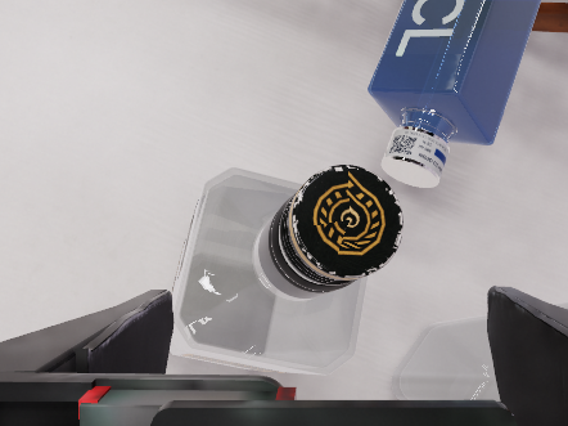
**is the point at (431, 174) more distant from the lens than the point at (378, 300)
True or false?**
False.

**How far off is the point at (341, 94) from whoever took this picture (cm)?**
~49.3 centimetres.

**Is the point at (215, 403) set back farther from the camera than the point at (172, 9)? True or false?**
False.

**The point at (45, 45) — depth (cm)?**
~46.2 centimetres.

